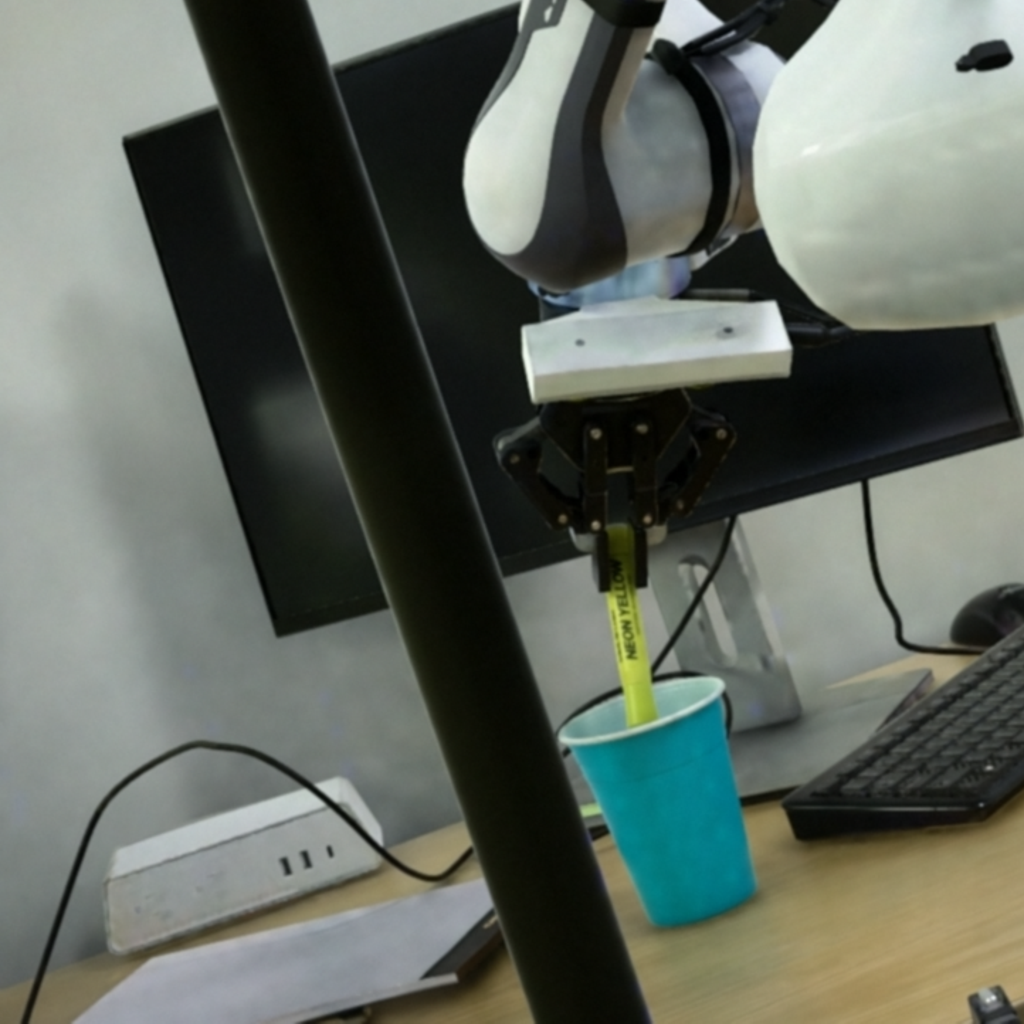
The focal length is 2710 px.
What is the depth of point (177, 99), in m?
1.893
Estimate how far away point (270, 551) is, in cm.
181.7
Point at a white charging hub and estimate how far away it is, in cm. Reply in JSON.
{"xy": [177, 898], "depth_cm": 180.0}
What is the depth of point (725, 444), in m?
1.491
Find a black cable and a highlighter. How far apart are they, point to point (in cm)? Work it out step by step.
Black cable: at (450, 870), depth ≈ 175.7 cm
Highlighter: at (623, 631), depth ≈ 151.3 cm
Difference in the image plane ≈ 20.7 cm
Depth difference = 175.7 - 151.3 = 24.4 cm
Total distance = √(difference in the image plane² + depth difference²) = √(20.7² + 24.4²) = 32.0 cm
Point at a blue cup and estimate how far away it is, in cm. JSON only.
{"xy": [685, 817], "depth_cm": 147.3}
